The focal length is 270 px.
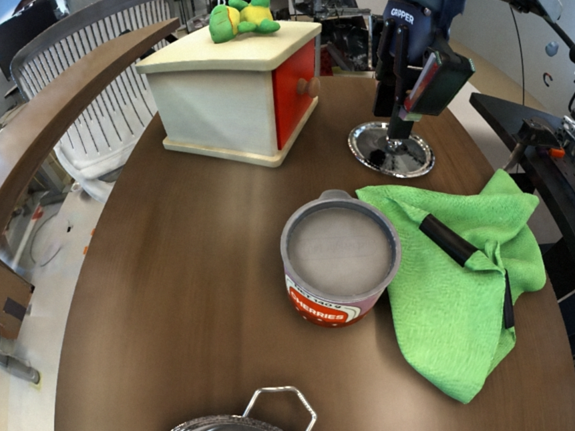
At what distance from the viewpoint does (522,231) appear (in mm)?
181

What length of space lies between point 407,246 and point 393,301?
0.046 m

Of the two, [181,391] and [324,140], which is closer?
[181,391]

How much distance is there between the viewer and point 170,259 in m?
0.199

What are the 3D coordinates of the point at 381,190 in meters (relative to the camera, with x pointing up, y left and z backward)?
(0.022, -0.082, -0.222)

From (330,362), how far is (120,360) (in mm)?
151

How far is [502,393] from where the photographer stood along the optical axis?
11.4 centimetres

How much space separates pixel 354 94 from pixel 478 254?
0.965 feet

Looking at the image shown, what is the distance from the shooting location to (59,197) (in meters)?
1.285

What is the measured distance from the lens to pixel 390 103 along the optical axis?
24.1cm

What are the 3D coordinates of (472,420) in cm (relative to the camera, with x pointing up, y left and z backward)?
(-13.6, -12.2, -10.8)

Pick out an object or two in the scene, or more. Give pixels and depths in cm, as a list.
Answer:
- green cloth (493, 256): 14.3 cm
- wooden box (265, 84): 19.2 cm
- steel pot lid (400, 153): 26.0 cm

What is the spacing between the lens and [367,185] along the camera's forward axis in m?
0.238

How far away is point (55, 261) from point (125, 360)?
1.378 meters

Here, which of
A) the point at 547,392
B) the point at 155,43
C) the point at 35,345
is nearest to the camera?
the point at 547,392

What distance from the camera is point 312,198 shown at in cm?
23.1

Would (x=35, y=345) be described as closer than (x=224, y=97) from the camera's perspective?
No

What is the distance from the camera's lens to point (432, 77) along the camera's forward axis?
0.455ft
